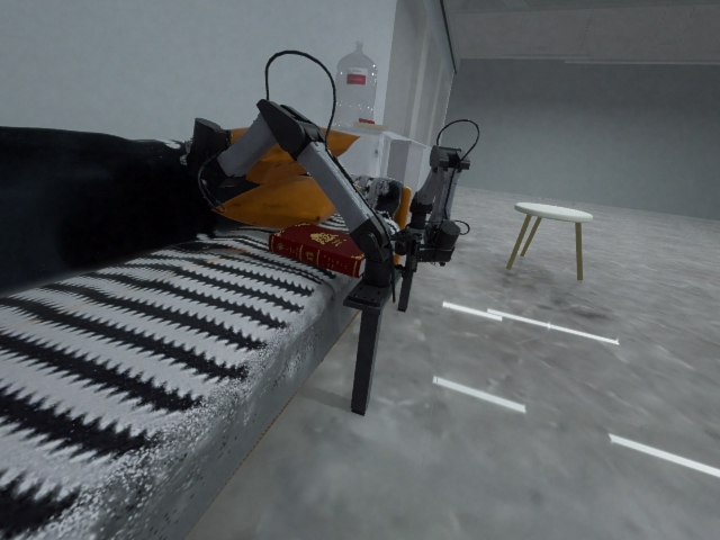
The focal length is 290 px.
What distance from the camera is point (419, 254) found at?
0.844 meters

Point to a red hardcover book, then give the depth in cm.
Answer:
[338,255], 73.7 cm

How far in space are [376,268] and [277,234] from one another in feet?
1.110

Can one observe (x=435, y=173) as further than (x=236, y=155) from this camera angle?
Yes

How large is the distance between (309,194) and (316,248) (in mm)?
341

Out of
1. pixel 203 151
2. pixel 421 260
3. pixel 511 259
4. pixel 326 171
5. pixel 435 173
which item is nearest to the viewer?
pixel 326 171

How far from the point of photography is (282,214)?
95.3cm

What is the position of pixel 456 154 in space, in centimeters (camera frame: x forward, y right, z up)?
(87.5, 29.4, 35.2)

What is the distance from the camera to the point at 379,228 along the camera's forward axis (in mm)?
596

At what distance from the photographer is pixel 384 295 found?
23.70 inches

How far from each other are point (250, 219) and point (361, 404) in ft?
2.303

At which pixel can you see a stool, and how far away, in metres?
(556, 213), 1.780 metres

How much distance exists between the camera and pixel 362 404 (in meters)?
0.778

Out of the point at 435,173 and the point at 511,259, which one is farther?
the point at 511,259

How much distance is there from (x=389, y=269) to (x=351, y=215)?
14.3 centimetres

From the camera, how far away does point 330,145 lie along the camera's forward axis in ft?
3.432

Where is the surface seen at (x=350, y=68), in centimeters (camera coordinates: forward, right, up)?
(174.4, -5.8, 122.8)

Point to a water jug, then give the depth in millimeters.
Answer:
[358, 83], 1762 millimeters

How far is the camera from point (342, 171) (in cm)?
60.3

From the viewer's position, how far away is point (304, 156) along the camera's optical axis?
0.597m
